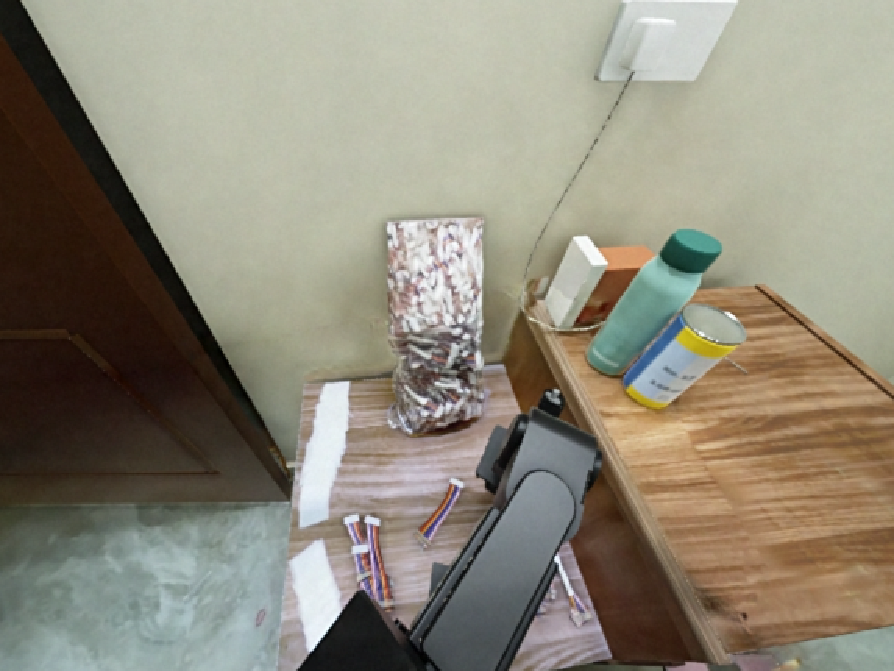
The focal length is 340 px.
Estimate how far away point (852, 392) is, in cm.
46.8
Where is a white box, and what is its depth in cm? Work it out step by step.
Location: (571, 291)
Edges: (554, 322), (593, 245)
Apparent size = √((593 - 554)² + (322 - 245)²) = 86 px
Physical size ≈ 13.1 cm
Distance = focal length × physical size / apparent size = 340 × 13.1 / 86 = 51.8 cm
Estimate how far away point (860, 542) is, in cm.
34.6
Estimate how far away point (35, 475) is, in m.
0.870
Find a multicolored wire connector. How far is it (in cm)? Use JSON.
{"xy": [389, 599], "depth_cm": 44.6}
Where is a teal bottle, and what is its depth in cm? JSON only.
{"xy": [643, 311], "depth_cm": 39.6}
